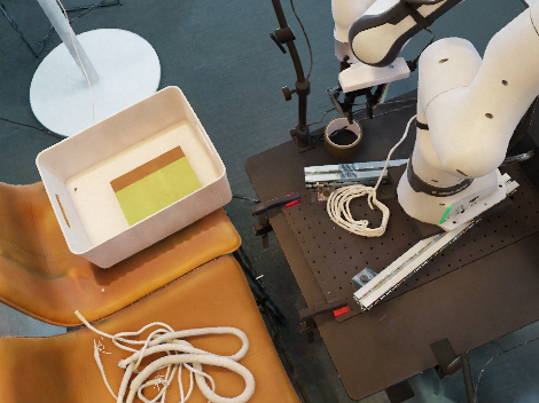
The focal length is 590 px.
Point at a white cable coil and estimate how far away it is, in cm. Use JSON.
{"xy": [384, 208], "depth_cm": 130.5}
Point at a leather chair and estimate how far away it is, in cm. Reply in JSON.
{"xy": [41, 277], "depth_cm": 135.3}
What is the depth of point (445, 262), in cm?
124.6
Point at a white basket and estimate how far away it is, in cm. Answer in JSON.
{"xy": [159, 132], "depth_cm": 154.6}
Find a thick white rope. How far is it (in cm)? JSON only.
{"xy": [138, 380], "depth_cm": 126.0}
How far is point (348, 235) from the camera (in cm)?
130.4
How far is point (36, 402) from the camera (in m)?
1.091
